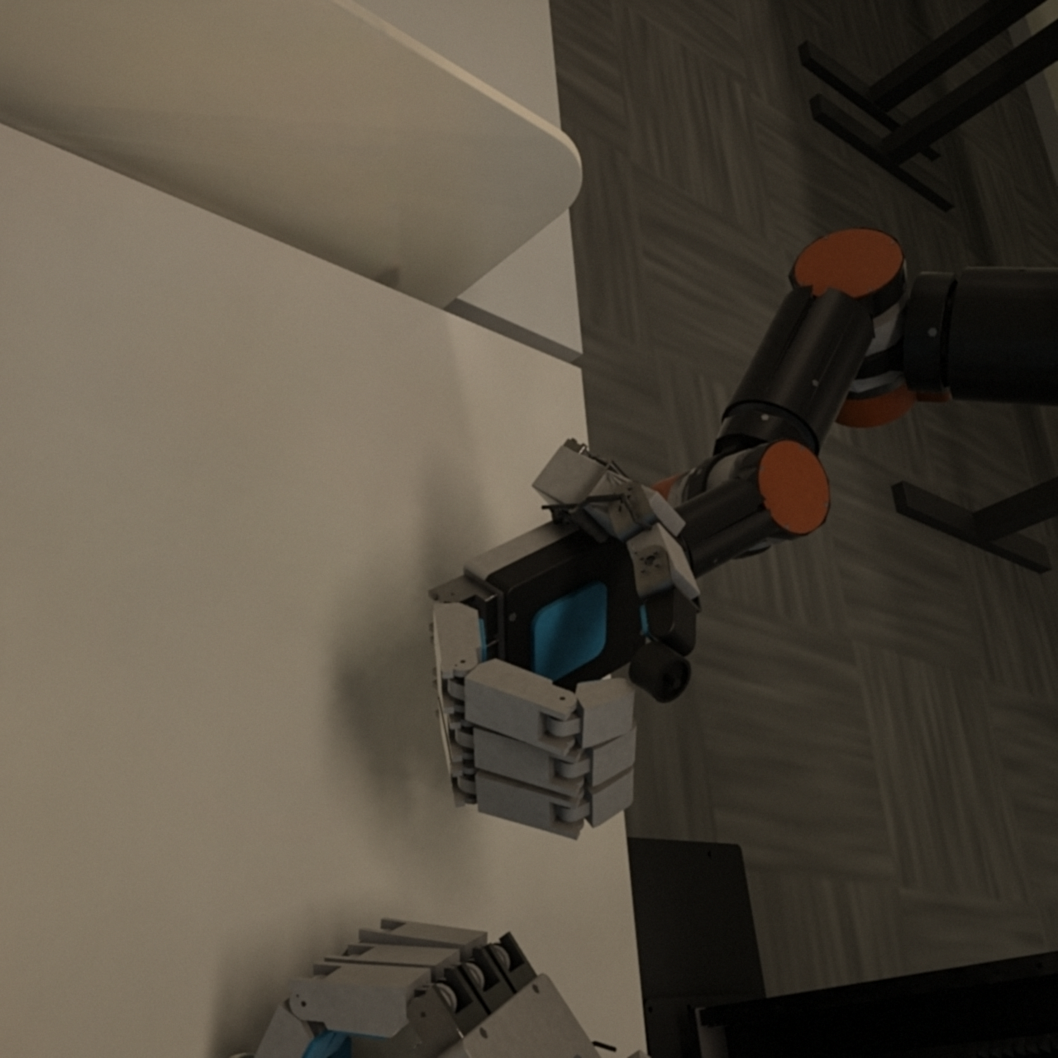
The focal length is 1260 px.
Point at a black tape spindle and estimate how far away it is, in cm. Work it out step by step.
Pixel: (671, 677)
Opposite edges: (634, 655), (685, 689)
Apparent span = sqrt((685 - 634)**2 + (689 - 655)**2) = 61 px
True span ~ 3.1 cm
Distance = focal length * true span / apparent span = 1260 * 3.1 / 61 = 64.0 cm
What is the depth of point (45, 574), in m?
0.685
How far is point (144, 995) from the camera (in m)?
0.635
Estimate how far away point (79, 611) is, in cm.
69.0
